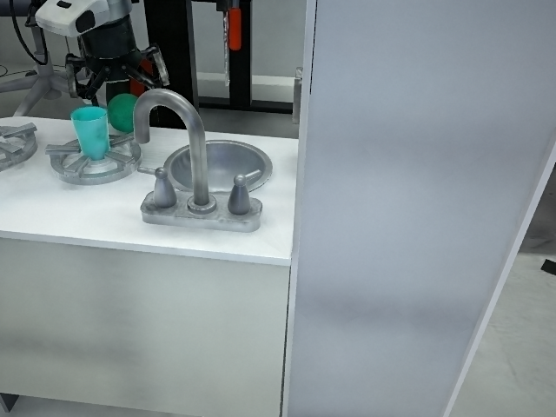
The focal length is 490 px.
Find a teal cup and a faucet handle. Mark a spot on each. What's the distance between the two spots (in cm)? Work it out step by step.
Teal cup: pixel (95, 139), depth ≈ 71.0 cm
Faucet handle: pixel (234, 203), depth ≈ 62.6 cm
Offset in the image plane ≈ 22.8 cm
Depth offset = 71.0 − 62.6 = 8.4 cm
Total distance = √(offset in the image plane² + depth offset²) = √(22.8² + 8.4²) = 24.3 cm
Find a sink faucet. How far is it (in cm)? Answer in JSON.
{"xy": [141, 129], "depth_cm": 60.9}
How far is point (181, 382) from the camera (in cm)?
78.3
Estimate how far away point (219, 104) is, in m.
1.913
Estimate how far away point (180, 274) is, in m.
0.639
